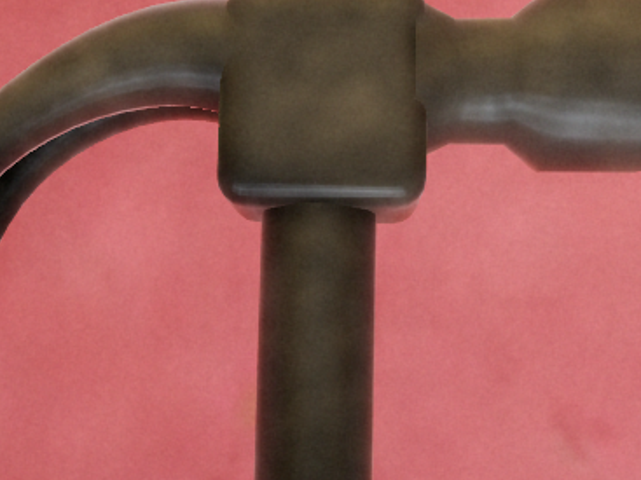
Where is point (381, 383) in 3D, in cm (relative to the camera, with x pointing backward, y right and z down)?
(-17.2, 1.3, 3.0)

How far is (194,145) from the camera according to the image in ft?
0.584

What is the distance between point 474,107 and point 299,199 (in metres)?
0.023

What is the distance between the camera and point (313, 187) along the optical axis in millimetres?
90

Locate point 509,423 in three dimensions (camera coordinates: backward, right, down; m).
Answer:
(-0.170, 0.039, 0.038)

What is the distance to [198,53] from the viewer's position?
9.3 centimetres

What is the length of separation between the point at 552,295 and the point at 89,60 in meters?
0.114

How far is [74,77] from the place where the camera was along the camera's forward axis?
0.308 ft

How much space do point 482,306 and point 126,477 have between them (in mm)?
84

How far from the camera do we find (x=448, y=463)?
6.68 inches

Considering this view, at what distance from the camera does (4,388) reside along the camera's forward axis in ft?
0.567

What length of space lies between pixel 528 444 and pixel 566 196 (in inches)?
2.08

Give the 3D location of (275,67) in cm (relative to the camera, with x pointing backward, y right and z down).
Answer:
(-9.2, -0.5, -1.9)

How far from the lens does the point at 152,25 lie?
9.4 centimetres

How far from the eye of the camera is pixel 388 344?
0.566 feet

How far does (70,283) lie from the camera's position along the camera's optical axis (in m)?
0.175
